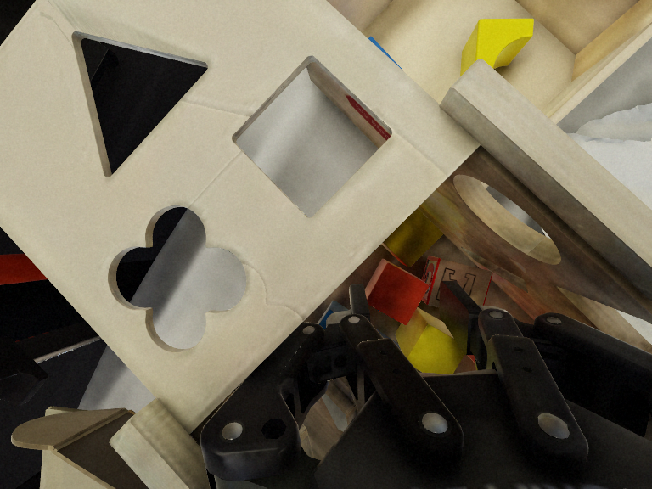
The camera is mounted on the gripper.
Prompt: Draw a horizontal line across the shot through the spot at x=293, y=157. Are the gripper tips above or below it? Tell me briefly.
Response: The gripper tips appear below the spot at x=293, y=157 in the shot.

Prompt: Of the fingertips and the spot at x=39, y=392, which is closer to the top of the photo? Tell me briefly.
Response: The fingertips are nearer the top of the photo than the spot at x=39, y=392.

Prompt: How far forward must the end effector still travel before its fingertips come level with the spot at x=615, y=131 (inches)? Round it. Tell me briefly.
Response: Approx. 2 in.

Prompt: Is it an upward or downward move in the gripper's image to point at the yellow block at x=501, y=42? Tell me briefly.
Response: Looks like up.

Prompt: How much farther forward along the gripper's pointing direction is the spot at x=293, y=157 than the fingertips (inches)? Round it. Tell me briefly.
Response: 3 in.

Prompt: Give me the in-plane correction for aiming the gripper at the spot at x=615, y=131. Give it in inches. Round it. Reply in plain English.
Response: 6 in right and 4 in up to line up with the spot at x=615, y=131.

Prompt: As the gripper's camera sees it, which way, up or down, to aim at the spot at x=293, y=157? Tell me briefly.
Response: Move up in the image.

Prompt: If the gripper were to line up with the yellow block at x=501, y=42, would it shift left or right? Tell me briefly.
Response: Looks like right.

